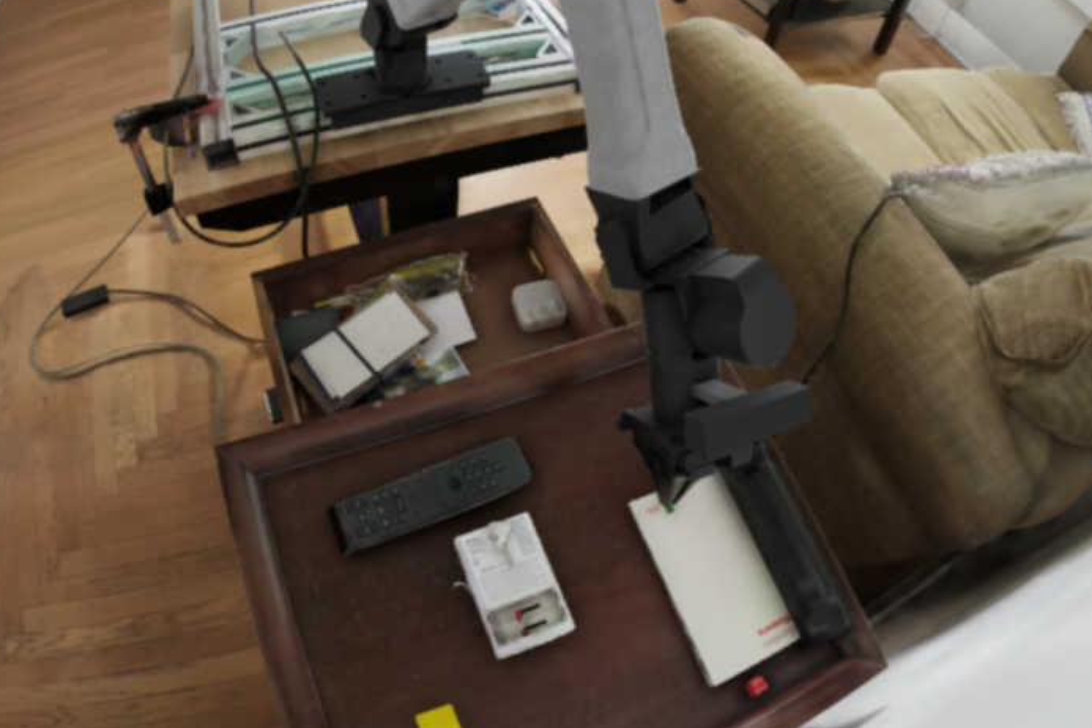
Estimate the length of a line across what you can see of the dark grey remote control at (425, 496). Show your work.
True size ≈ 18.1 cm
Endpoints: (334, 533), (524, 458)
Apparent size = √((524 - 334)² + (533 - 458)²) = 204 px
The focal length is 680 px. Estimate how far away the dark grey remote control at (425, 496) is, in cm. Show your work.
Depth = focal length · true size / apparent size = 680 · 18.1 / 204 = 60.3 cm
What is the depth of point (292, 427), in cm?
60.2
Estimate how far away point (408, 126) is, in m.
0.801
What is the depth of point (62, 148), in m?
1.803
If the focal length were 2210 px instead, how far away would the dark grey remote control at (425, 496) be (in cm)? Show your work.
Depth = focal length · true size / apparent size = 2210 · 18.1 / 204 = 196.1 cm
